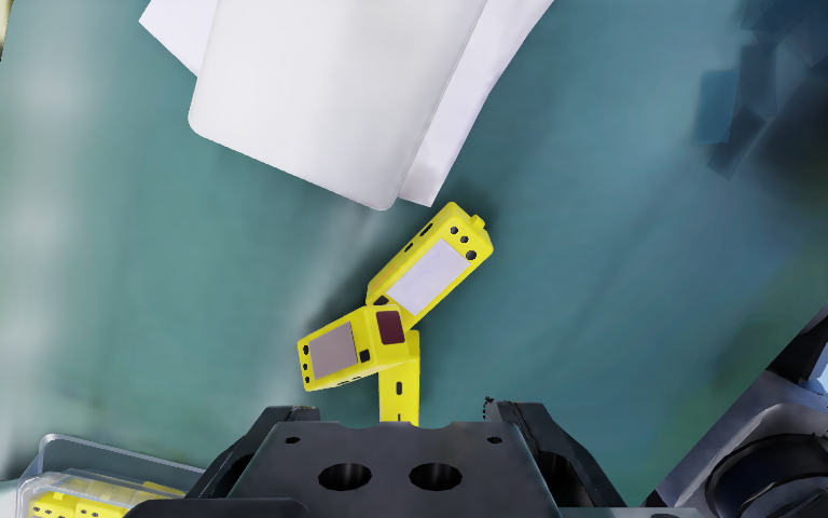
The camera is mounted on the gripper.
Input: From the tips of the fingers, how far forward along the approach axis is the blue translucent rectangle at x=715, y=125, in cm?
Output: 7.4 cm
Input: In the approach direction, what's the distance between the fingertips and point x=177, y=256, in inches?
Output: 3.8 in
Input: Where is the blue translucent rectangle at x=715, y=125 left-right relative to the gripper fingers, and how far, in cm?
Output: 13.3 cm to the right
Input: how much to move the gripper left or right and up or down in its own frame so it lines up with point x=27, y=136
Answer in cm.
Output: 16.6 cm to the left, then 9.4 cm up
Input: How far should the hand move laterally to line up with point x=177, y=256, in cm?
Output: 11.3 cm to the left
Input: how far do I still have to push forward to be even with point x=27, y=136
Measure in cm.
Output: 7.5 cm
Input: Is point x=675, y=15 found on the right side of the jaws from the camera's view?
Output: Yes
